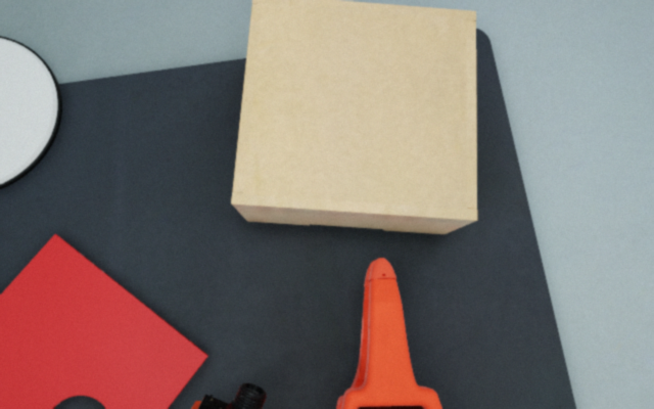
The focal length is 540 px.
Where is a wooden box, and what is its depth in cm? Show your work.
Position in the image: (390, 145)
Edges: (241, 107), (477, 123)
Apparent size = sqrt((477 - 241)**2 + (123 - 107)**2) = 237 px
Physical size ~ 12.3 cm
Depth = focal length * physical size / apparent size = 540 * 12.3 / 237 = 28.0 cm
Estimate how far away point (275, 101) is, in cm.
27.9
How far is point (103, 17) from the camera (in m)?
0.365
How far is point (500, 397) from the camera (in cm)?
31.5
